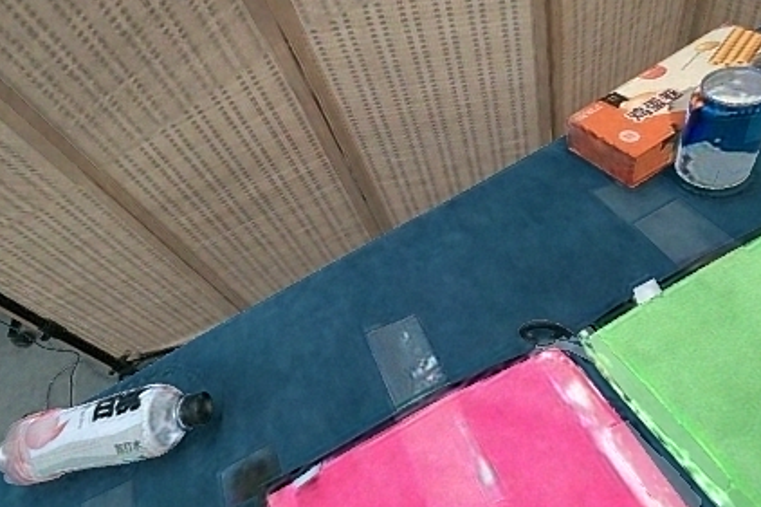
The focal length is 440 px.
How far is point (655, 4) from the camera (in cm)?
107.9
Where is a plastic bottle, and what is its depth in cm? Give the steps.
Position in the image: (65, 448)
Edges: (85, 404), (100, 466)
Size in pixels = sqrt((100 - 85)**2 + (466 - 404)**2) = 64 px
Actual size ~ 5.8 cm
Depth = focal length * actual size / size in pixels = 440 * 5.8 / 64 = 39.9 cm
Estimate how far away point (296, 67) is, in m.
0.716
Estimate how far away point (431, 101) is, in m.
0.918
